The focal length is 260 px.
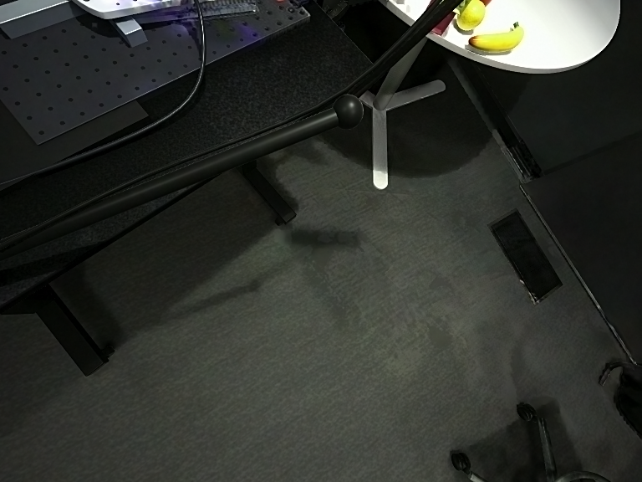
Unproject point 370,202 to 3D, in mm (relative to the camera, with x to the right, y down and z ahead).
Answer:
(250, -191, 1316)

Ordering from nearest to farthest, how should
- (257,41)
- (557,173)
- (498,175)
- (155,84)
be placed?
(155,84)
(257,41)
(557,173)
(498,175)

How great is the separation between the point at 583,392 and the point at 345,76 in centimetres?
185.5

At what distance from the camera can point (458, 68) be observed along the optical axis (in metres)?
1.65

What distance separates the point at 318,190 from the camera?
50.20 inches

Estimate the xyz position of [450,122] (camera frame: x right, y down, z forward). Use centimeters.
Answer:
(76.1, -69.7, 154.2)

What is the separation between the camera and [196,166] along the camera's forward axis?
0.25 metres

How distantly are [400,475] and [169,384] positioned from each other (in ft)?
3.23

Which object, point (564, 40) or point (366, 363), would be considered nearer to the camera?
point (564, 40)

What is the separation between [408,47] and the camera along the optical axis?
0.755ft

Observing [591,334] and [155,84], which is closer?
[155,84]

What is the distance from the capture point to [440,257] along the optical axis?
1.32 meters

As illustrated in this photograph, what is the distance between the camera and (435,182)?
142.4 centimetres

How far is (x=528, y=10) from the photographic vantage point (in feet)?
2.33

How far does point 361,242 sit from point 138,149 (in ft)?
3.32

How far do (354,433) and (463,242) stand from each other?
1032mm

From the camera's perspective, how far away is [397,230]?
131.1 cm
